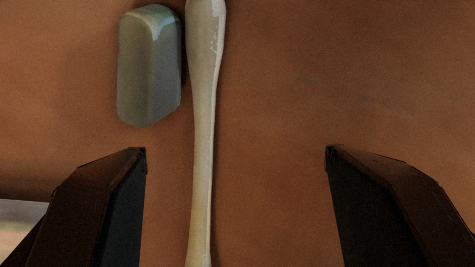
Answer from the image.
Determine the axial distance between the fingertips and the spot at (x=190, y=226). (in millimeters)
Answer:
27mm.
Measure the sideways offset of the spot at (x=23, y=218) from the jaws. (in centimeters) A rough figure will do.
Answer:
Left: 5cm.
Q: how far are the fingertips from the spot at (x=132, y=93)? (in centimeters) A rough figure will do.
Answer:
3cm.
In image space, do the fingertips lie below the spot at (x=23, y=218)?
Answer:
No.
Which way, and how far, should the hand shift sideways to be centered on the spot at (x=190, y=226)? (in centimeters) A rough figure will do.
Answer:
Left: 1cm.
